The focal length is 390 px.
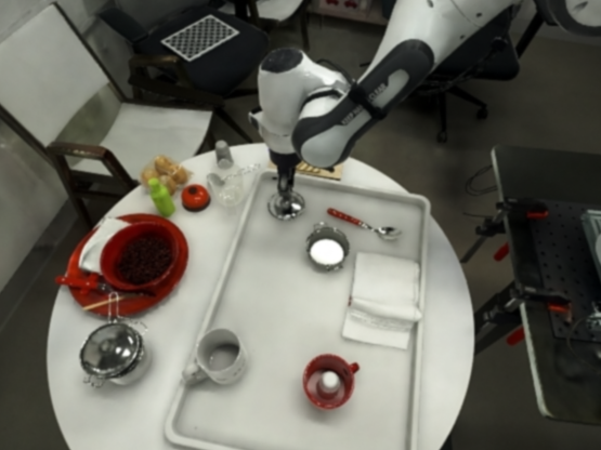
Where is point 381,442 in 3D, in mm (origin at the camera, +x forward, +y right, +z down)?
(685, 149, 399)

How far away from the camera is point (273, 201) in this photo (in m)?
0.973

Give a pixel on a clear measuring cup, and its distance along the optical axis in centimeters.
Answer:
(225, 186), 100.7 centimeters

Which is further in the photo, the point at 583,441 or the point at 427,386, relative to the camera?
the point at 583,441

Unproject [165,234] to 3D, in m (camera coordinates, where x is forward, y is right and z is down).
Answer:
(0.879, -0.304, 0.022)

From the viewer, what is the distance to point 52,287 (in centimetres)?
165.1

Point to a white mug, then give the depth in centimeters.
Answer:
[214,351], 76.9 centimeters

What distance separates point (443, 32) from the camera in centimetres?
48.7

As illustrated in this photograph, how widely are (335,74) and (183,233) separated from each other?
0.518 meters

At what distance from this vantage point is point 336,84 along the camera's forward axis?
64.6cm

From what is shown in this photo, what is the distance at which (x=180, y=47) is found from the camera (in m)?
1.683

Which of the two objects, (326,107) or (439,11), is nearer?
(439,11)

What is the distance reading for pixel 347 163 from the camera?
1.063 meters

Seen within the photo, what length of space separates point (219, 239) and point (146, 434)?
1.389 ft

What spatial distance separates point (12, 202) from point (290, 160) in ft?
4.232

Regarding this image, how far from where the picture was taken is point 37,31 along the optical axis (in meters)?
1.380

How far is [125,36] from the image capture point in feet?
4.795

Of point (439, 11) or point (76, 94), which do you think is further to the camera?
point (76, 94)

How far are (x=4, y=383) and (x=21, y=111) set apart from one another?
3.216 feet

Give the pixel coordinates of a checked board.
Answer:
(207, 28)

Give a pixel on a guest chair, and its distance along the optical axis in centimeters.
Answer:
(62, 60), 146.3 centimeters
